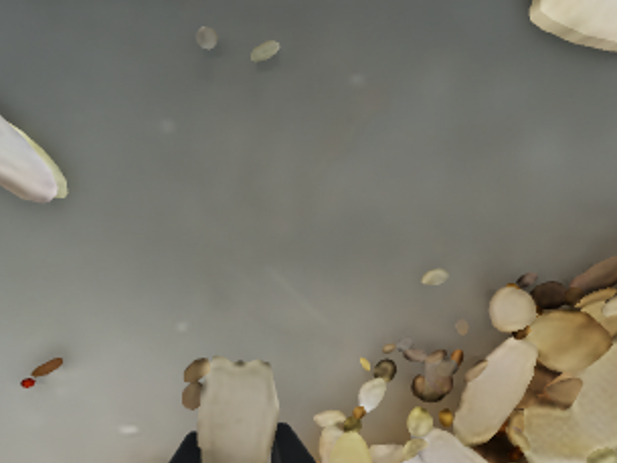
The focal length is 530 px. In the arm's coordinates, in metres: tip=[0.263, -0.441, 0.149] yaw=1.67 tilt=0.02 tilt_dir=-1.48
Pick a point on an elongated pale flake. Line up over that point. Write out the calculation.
Elongated pale flake: at (21, 174)
Where the gripper would land: (240, 315)
Gap right in the picture ≈ -0.058 m
Gap up in the picture ≈ 0.043 m
Picture right, in the arm's axes = (cos(yaw), sin(yaw)) = (cos(1.67), sin(1.67)) = (-0.099, 0.995)
Picture up, in the arm's axes = (-sin(yaw), cos(yaw)) = (-0.995, -0.099)
Move = gap right * picture right + gap up * picture up = -0.058 * (-0.099, 0.995) + 0.043 * (-0.995, -0.099) = (-0.037, -0.062) m
New position = tip + move = (0.263, -0.441) + (-0.037, -0.062) = (0.226, -0.503) m
Distance to move = sqrt((-0.037)^2 + (-0.062)^2) = 0.072 m
Lined up already (within 0.02 m)? 0.072 >= 0.02, so no
